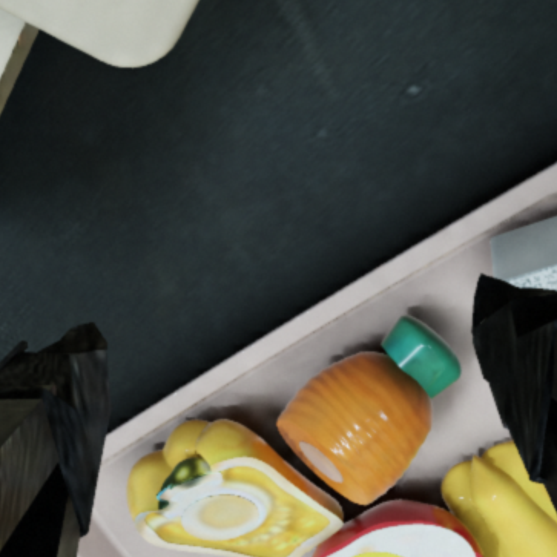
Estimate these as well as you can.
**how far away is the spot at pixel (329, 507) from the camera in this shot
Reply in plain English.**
29.6 centimetres, roughly.

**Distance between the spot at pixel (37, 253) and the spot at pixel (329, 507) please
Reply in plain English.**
About 11.3 centimetres.

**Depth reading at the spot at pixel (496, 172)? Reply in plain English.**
Estimated at 26.4 centimetres.

